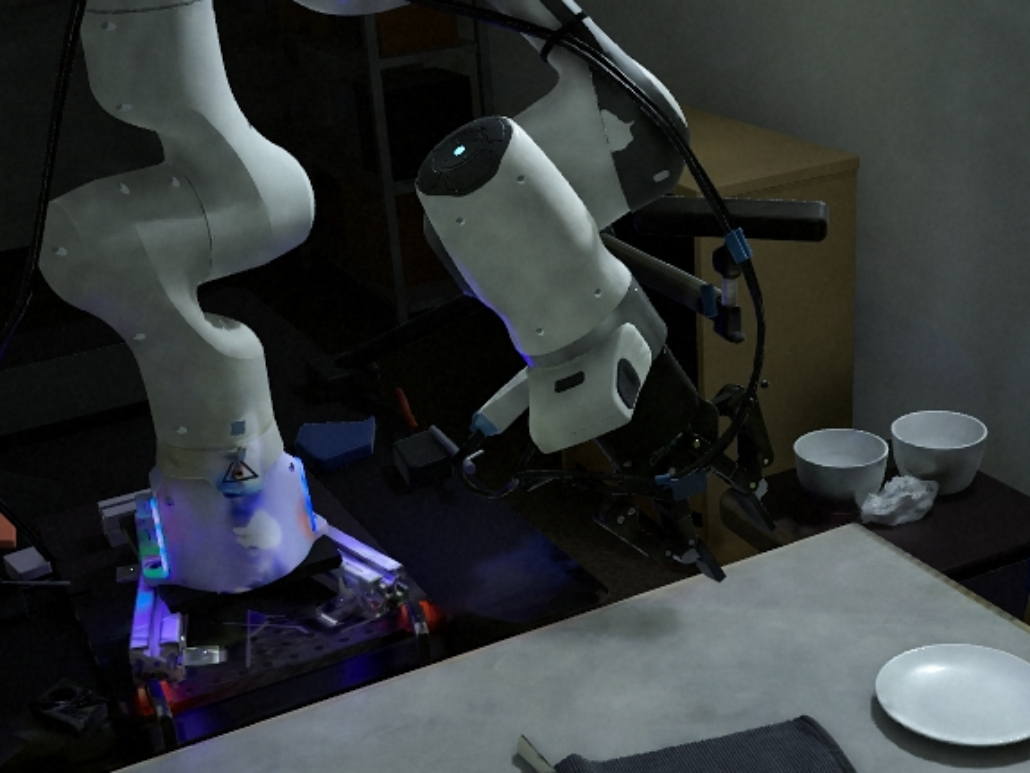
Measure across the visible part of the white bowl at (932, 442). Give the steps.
True size ~ 12.4 cm
Edges: (894, 452), (983, 452)
Size in pixels = 983 - 894 = 89 px
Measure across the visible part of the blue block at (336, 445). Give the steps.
True size ~ 9.3 cm
Edges: (296, 450), (372, 442)
Size in pixels = sqrt((372 - 296)**2 + (450 - 442)**2) = 76 px
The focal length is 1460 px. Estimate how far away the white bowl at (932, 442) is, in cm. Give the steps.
Distance = focal length * true size / size in pixels = 1460 * 12.4 / 89 = 203.4 cm
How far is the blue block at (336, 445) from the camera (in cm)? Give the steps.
Distance = focal length * true size / size in pixels = 1460 * 9.3 / 76 = 178.7 cm
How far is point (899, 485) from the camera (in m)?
2.092
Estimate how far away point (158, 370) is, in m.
1.287
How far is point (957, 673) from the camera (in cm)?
120.0
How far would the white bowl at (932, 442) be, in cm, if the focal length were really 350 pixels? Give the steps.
Distance = focal length * true size / size in pixels = 350 * 12.4 / 89 = 48.8 cm
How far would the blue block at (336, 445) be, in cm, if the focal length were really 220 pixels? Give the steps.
Distance = focal length * true size / size in pixels = 220 * 9.3 / 76 = 26.9 cm
